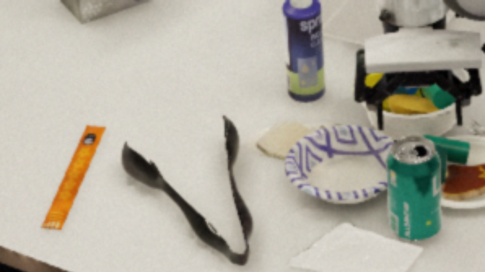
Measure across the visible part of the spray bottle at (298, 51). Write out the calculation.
Real span: about 5.0 cm
Edge pixels: (284, 52), (323, 50)
Span in the image = sqrt((323 - 284)^2 + (52 - 50)^2) = 39 px
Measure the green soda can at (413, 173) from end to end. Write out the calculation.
Real span: about 13.1 cm
Edge pixels: (412, 135), (415, 242)
Span in the image = sqrt((415 - 412)^2 + (242 - 135)^2) = 107 px
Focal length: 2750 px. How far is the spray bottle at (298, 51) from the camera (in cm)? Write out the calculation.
Distance from the camera = focal length * real span / span in the image = 2750 * 5.0 / 39 = 352.6 cm
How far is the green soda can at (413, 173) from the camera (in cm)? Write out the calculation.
Distance from the camera = focal length * real span / span in the image = 2750 * 13.1 / 107 = 336.7 cm
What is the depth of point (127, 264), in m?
3.351
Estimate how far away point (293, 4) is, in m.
3.521
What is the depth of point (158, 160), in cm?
351.6
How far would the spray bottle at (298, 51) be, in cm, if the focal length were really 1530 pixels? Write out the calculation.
Distance from the camera = focal length * real span / span in the image = 1530 * 5.0 / 39 = 196.2 cm
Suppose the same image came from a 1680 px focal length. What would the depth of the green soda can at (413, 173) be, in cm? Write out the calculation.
Distance from the camera = focal length * real span / span in the image = 1680 * 13.1 / 107 = 205.7 cm
